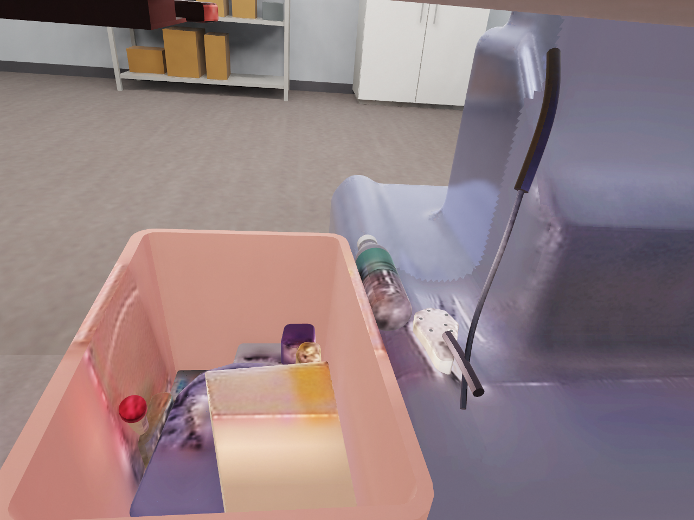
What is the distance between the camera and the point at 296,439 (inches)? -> 17.0
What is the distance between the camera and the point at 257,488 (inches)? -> 15.2
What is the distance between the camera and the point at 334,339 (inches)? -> 23.6
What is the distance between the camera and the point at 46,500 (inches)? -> 12.3
